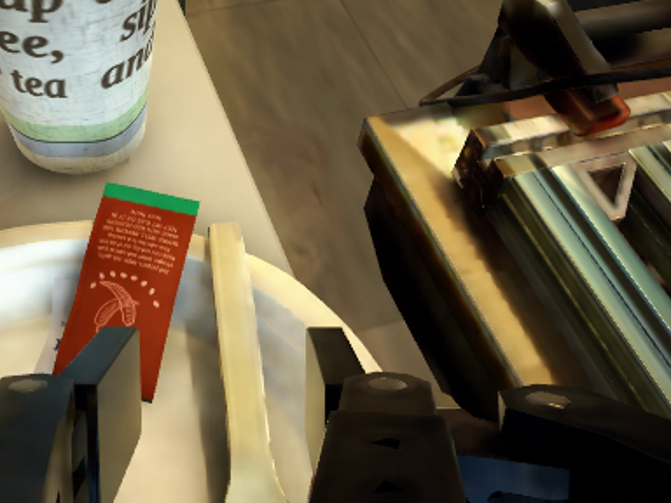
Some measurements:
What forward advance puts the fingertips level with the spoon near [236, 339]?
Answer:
10.8 cm
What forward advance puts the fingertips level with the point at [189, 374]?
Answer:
11.8 cm
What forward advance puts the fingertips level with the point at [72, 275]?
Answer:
13.3 cm
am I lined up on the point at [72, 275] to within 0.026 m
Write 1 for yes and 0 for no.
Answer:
0
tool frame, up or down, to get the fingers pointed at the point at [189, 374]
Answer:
down
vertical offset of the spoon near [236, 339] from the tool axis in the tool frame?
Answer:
2.0 cm down
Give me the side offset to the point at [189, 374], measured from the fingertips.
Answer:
1.7 cm left
